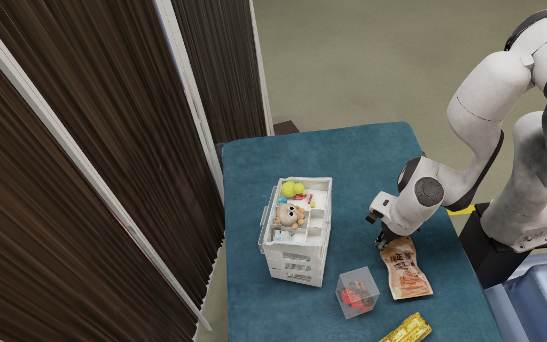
The camera sees the plush keychain at 284,216 at a depth of 1074 millimetres.
The camera sees the clear box at 358,292 at a depth of 1071 millimetres.
The camera sees the spout pouch at 411,282 at a depth of 1155 millimetres.
The camera sees the spot at 249,186 at a depth of 1455 millimetres.
